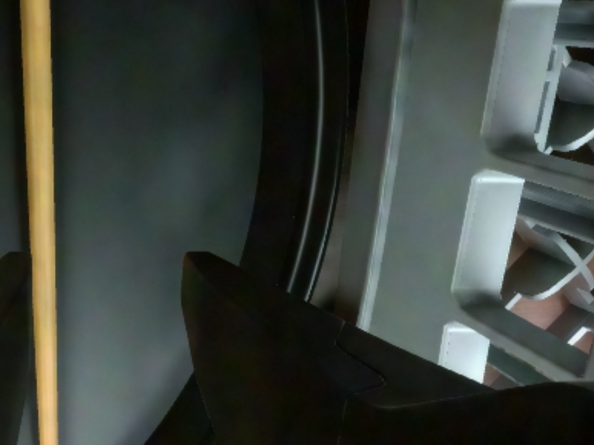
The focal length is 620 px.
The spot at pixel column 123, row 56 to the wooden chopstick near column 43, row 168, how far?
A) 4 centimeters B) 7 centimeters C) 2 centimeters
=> A
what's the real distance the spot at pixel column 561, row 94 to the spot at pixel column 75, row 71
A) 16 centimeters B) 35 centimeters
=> A
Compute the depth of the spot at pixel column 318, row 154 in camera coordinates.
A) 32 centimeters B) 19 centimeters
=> B
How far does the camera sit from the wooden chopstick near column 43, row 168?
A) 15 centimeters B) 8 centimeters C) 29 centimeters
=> A
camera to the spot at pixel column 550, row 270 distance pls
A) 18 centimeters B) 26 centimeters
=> B
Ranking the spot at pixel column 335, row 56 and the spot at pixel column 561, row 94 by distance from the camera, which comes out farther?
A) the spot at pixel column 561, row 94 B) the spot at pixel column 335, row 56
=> A
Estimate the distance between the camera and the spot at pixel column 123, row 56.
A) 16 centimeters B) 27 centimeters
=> A
